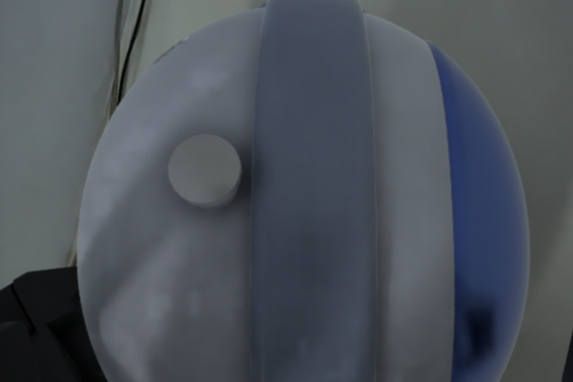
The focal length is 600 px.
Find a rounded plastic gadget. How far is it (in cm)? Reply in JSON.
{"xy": [259, 157], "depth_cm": 8.5}
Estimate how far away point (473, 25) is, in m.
0.25
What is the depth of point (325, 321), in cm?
8.2
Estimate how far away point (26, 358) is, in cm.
9.8
